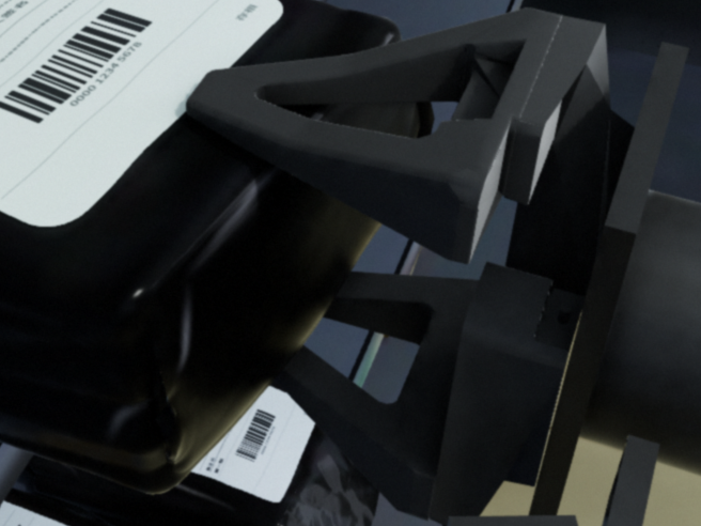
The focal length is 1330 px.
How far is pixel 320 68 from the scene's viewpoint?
0.984ft

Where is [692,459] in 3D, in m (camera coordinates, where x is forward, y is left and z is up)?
(0.288, -0.070, -0.040)

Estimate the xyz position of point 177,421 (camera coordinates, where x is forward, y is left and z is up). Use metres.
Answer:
(0.279, 0.036, -0.033)

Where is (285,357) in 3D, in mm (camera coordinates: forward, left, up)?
(318, 15, -22)

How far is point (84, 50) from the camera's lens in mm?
317

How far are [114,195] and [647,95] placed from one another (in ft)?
0.370

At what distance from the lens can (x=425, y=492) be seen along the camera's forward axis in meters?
0.317

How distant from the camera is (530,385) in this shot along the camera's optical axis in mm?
284

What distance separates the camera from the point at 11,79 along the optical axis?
308 millimetres

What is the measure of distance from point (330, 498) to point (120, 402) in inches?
24.79

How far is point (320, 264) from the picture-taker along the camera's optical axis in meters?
0.319

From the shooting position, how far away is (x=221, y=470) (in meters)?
0.878

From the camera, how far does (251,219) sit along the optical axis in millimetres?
287

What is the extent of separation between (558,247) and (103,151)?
0.352ft

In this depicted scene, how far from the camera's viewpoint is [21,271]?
267mm
